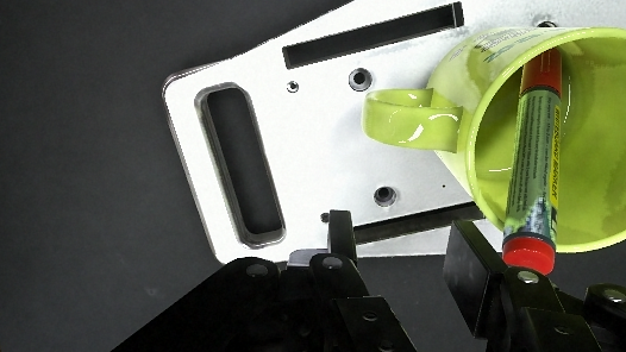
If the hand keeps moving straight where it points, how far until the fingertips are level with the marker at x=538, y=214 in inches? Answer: 0.4 inches
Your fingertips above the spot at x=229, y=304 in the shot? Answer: Yes
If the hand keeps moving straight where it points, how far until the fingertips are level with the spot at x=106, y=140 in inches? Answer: 5.6 inches
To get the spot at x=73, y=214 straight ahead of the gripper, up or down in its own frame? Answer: Down
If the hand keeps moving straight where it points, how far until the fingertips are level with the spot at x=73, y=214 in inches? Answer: 5.6 inches
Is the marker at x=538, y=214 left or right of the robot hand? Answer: Right
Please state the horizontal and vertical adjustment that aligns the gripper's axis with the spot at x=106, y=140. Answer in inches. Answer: 6.3 inches to the left and 0.0 inches up
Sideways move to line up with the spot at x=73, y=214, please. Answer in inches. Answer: 7.4 inches to the left
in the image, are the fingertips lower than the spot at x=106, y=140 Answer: Yes
